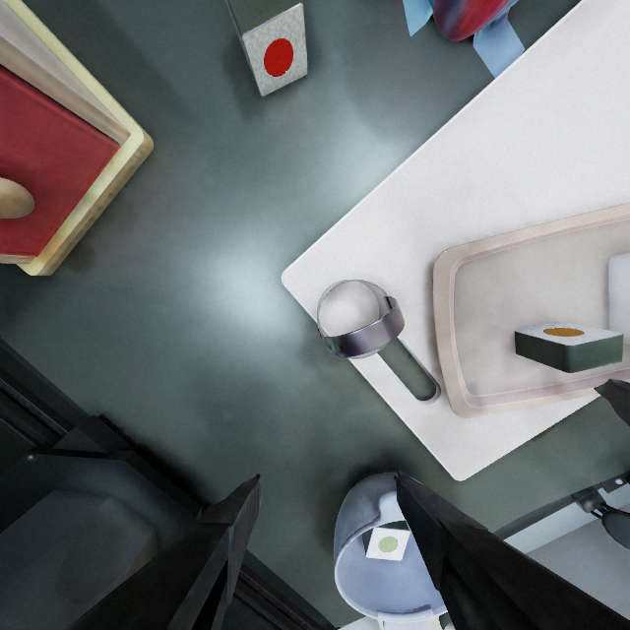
direct distance the grey cylinder at <390, 307>–the sushi slice at <273, 25>: 17.4 cm
farther of the spot at pixel <300, 382> and the grey cylinder at <390, 307>: the spot at pixel <300, 382>
estimated depth of the sushi slice at <273, 25>: 10.7 cm
true distance the spot at pixel <300, 382> to the spot at pixel <314, 551>: 21.7 cm
